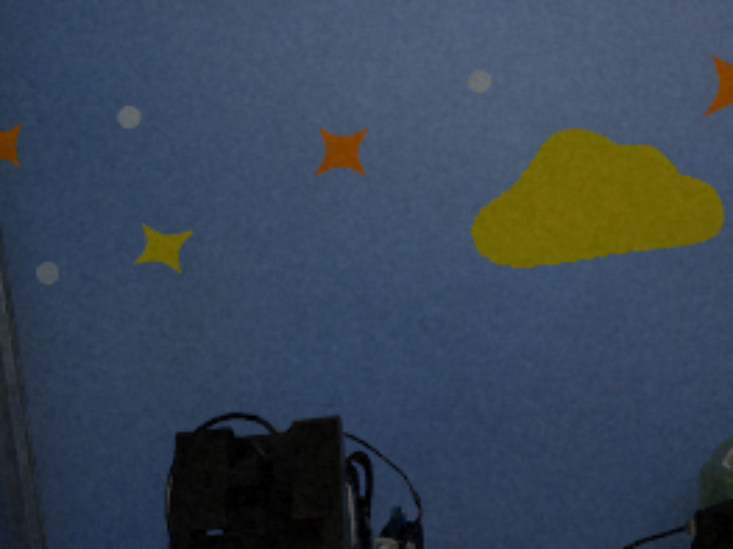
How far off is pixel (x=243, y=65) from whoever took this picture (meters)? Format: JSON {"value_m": 1.33}
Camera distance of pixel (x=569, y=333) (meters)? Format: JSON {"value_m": 1.35}
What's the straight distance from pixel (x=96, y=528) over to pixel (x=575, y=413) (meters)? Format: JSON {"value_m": 0.51}
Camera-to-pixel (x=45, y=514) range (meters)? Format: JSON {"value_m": 1.35}
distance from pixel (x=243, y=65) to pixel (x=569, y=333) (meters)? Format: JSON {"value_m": 0.43}
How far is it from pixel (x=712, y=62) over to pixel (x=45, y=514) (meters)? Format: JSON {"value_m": 0.82}
